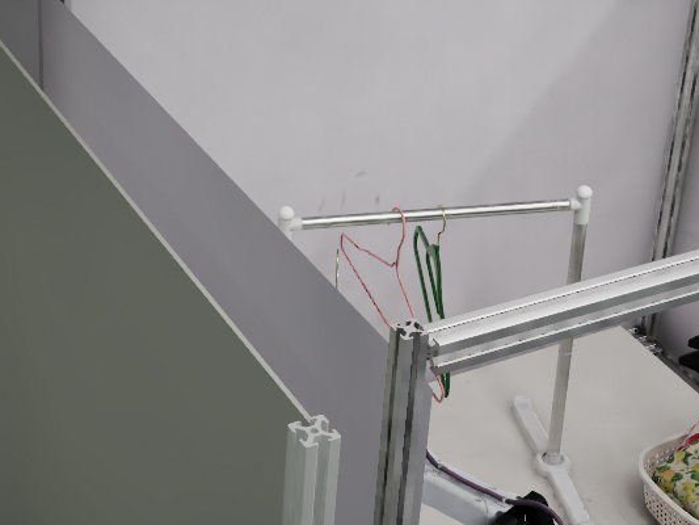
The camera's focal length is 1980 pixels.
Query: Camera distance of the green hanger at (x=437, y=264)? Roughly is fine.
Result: 3.1m.
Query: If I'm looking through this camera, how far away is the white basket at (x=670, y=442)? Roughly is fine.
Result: 3.4m.
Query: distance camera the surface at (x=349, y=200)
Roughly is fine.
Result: 3.3m.
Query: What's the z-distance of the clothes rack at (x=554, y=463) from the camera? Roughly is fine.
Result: 3.4m.
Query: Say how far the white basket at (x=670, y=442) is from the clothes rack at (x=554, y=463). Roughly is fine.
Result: 0.2m.
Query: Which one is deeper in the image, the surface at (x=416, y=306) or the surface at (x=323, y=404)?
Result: The surface at (x=416, y=306).
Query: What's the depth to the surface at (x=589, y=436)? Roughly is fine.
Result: 3.5m.
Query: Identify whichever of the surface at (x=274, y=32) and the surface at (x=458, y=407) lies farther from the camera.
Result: The surface at (x=458, y=407).
